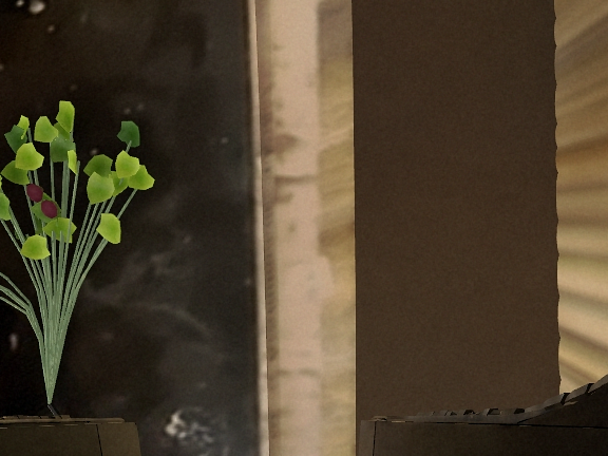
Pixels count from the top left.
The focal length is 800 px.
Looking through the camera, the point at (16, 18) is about 251 mm away.
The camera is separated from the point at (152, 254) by 252 mm.
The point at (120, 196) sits 251 mm from the camera.
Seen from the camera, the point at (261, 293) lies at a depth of 252 mm.
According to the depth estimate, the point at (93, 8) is 250 mm from the camera.
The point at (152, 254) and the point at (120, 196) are 21 mm apart.
